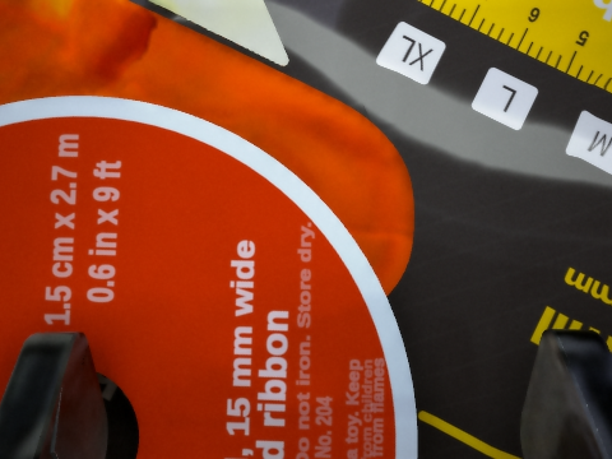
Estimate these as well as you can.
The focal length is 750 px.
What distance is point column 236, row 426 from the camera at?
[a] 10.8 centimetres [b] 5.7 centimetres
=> a
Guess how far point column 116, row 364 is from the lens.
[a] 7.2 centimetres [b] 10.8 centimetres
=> b
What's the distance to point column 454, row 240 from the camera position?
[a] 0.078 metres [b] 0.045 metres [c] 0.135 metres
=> c
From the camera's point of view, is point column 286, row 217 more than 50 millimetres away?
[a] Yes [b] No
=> a
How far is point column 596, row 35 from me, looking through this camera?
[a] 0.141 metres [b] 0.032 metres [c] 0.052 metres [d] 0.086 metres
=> a
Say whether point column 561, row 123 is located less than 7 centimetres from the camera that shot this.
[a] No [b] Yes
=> a
